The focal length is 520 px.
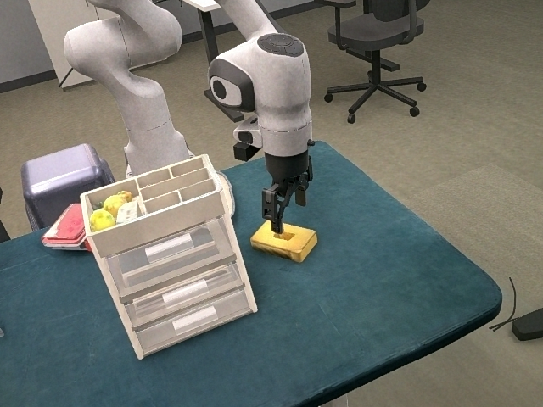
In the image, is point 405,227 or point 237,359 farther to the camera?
point 405,227

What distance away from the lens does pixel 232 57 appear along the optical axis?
80.6 centimetres

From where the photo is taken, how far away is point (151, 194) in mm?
799

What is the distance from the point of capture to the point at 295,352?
79.9 cm

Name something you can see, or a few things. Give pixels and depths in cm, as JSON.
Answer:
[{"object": "yellow block", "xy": [291, 242], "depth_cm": 98.5}, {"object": "yellow lemon-like toy", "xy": [102, 222], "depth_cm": 71.1}, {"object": "white drawer box", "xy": [149, 261], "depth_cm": 73.7}]

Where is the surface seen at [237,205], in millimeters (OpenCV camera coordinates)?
(-75, 5, 1159)

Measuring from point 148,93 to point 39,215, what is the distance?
45.4 cm

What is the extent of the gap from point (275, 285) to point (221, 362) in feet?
0.599

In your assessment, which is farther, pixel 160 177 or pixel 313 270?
pixel 313 270

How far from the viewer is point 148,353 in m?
0.832

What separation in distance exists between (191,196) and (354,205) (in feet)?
1.422

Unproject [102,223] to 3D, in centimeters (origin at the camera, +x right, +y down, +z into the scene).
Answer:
(-23.3, 2.7, 71.0)

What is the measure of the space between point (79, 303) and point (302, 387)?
0.463m

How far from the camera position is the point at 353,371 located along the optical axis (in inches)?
29.74

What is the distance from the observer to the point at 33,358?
0.864m

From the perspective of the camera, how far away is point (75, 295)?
982 mm

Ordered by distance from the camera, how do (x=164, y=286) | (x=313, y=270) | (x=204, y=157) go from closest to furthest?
(x=164, y=286) → (x=204, y=157) → (x=313, y=270)

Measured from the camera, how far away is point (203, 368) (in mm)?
798
